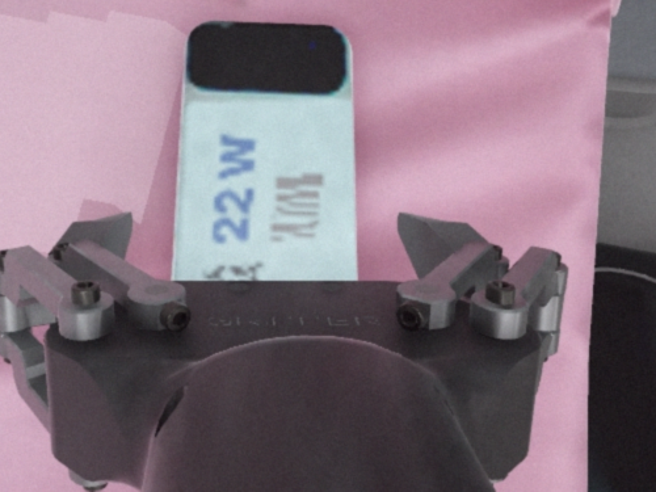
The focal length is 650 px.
Estimate the vertical offset, in the gripper frame, from the end-effector axis to the power bank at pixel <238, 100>. Tell me briefly.
Answer: Looks like 3.8 cm up.
Tell me whether pixel <307, 109> is above or below the gripper axis in the wrist view, and how far. Answer in a sentence.
Answer: Moving 3.5 cm up aligns it.
Can you confirm pixel <307, 109> lies to the right of the end effector?
Answer: yes
how far ahead along the gripper direction is the power bank
Tell me briefly.
Answer: Looks like 2.5 cm.
Approach-axis distance from fingertips to pixel <197, 127>, please. Tell me briefly.
Answer: Something like 2.0 cm.
Measure how far pixel <287, 147> sits above or below the gripper's centerline in the wrist view. Tell me briefly.
Answer: 2.1 cm up in the wrist view.
Is pixel <197, 127> to your left, gripper-wise?
Answer: yes
